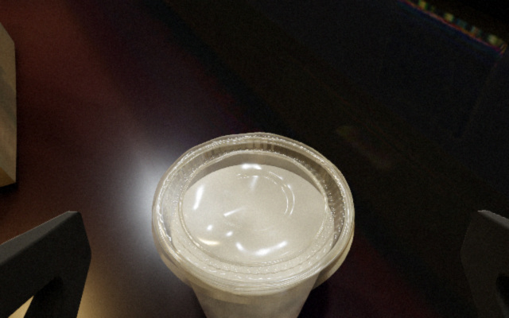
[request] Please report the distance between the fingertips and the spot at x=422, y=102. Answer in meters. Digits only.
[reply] 0.261
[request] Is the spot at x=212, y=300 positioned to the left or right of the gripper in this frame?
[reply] left
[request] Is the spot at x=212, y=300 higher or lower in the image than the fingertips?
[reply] lower
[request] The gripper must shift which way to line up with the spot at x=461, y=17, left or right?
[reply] right
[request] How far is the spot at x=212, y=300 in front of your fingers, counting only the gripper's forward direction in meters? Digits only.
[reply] 0.048
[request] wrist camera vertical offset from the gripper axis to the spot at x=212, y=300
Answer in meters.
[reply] down: 0.080
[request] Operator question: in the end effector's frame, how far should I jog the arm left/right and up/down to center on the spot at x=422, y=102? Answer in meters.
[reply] right: 0.122 / down: 0.064
